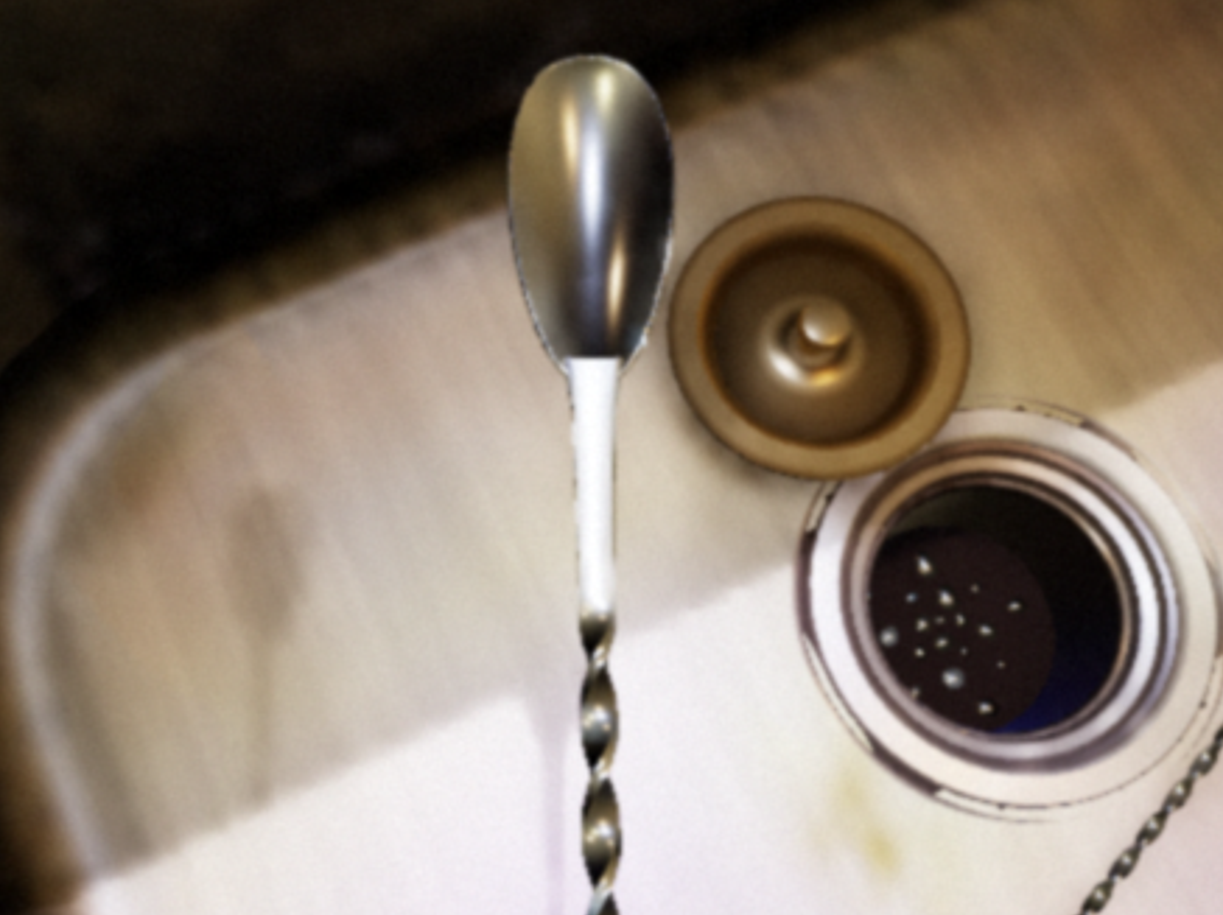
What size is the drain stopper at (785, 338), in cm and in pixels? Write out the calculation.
Physical size ≈ 8.2 cm
Edge pixels: (666, 338), (970, 338)
Apparent size = 970 − 666 = 304 px
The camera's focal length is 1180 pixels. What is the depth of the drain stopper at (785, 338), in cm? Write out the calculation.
Depth = focal length × physical size / apparent size = 1180 × 8.2 / 304 = 31.8 cm
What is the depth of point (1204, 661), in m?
0.306
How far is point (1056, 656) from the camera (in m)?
0.356
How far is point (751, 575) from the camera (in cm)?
31.5
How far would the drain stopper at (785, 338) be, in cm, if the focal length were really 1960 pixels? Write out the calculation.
Depth = focal length × physical size / apparent size = 1960 × 8.2 / 304 = 52.9 cm
